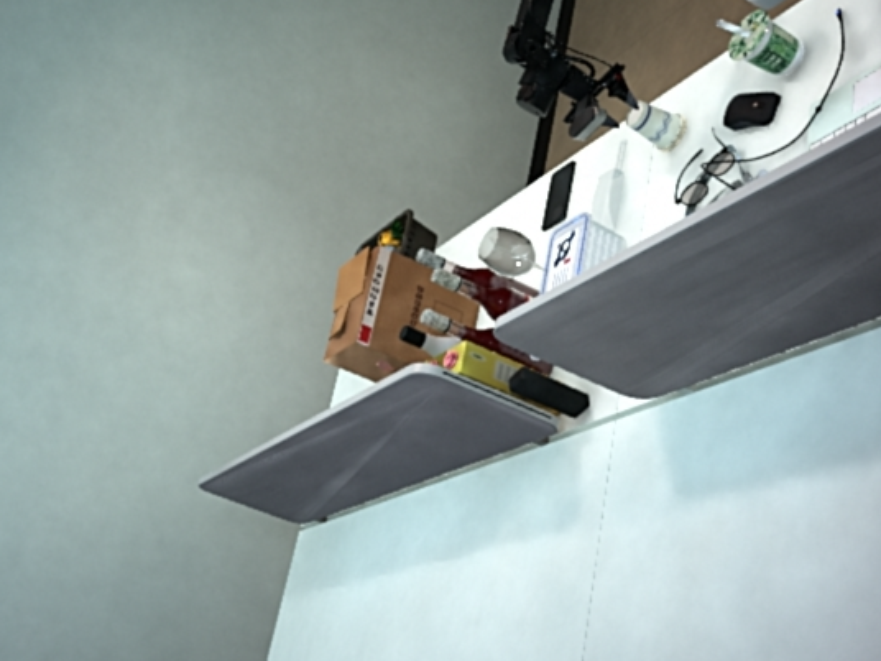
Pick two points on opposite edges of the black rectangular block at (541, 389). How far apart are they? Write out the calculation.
Real size ≈ 16.2 cm
Endpoints: (511, 376), (588, 409)
Size in pixels = √((588 − 511)² + (409 − 376)²) = 84 px
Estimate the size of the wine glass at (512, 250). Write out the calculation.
Real size ≈ 11.1 cm
Endpoints: (482, 263), (532, 242)
Size in pixels = √((532 − 482)² + (263 − 242)²) = 54 px
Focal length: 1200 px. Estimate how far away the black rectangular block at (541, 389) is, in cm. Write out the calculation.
Depth = focal length × real size / size in pixels = 1200 × 16.2 / 84 = 231.4 cm
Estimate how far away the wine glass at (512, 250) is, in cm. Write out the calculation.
Depth = focal length × real size / size in pixels = 1200 × 11.1 / 54 = 246.7 cm
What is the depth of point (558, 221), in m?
2.676
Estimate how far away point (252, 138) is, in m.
4.105
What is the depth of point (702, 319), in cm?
177.5
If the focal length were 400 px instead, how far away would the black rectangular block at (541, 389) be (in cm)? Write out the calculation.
Depth = focal length × real size / size in pixels = 400 × 16.2 / 84 = 77.1 cm
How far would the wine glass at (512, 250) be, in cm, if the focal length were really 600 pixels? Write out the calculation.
Depth = focal length × real size / size in pixels = 600 × 11.1 / 54 = 123.3 cm
